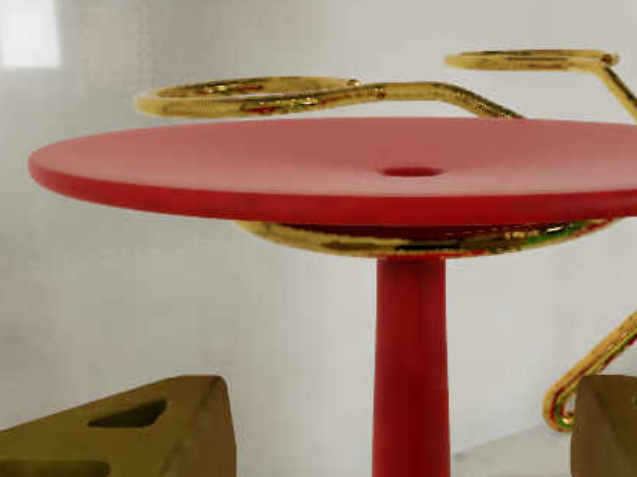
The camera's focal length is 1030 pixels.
The distance between the lens and the red wine glass at (448, 170) is 110 mm.
The distance from the camera to the spot at (83, 458) is 84 mm.
Measured in 3D, the distance from the spot at (246, 420) to the red wine glass at (448, 170) is 542 mm.
From the viewpoint, the spot at (285, 309) is farther than the spot at (491, 221) by approximately 563 mm.
The distance between the lens and the spot at (502, 327) is 735 mm.
Along the camera's viewing axis, the spot at (515, 163) is 111 mm out.
Measured from the camera, the spot at (246, 420) is 635 mm away.
The picture puts the spot at (8, 294) at a depth of 545 mm.
